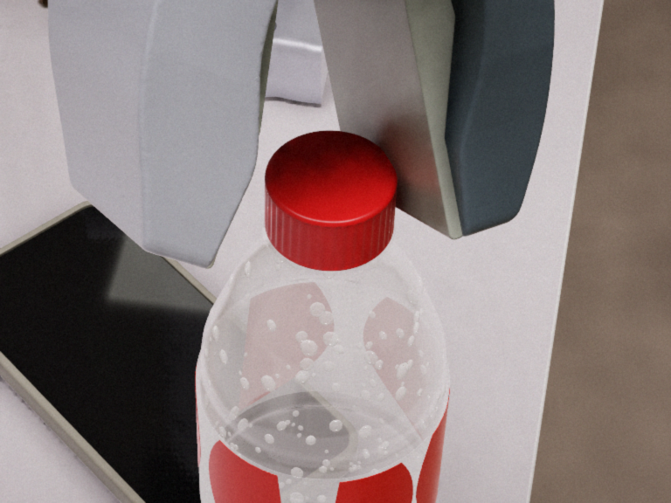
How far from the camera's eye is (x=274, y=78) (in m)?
0.777

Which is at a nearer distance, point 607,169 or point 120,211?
point 120,211

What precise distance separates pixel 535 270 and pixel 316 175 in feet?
0.973

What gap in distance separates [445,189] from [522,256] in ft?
1.028

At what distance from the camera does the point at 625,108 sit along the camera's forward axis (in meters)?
1.875

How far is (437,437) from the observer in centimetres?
49.3

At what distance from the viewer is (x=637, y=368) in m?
1.662

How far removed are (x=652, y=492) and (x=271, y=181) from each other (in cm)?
118.5

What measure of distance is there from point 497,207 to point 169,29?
0.088 m

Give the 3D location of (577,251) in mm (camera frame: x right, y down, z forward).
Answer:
(215, 0, 1750)

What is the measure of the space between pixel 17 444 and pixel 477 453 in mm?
157

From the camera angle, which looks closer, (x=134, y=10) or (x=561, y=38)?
(x=134, y=10)

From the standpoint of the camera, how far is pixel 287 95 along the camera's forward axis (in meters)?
0.782

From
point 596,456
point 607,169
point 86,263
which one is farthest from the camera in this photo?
point 607,169

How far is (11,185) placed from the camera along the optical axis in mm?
751

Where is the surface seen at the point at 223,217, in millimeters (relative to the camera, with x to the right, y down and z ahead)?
(-23, -7, 400)

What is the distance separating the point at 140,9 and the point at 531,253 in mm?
370

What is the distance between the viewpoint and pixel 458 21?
0.416 meters

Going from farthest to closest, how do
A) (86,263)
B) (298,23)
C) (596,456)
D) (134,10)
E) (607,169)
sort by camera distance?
1. (607,169)
2. (596,456)
3. (298,23)
4. (86,263)
5. (134,10)

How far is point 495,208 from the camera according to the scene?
426 millimetres

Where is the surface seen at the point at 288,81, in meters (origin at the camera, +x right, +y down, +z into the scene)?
(-0.018, -0.067, 0.776)

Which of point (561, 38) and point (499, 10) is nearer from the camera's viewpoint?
point (499, 10)

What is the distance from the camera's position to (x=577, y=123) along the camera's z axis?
781 mm
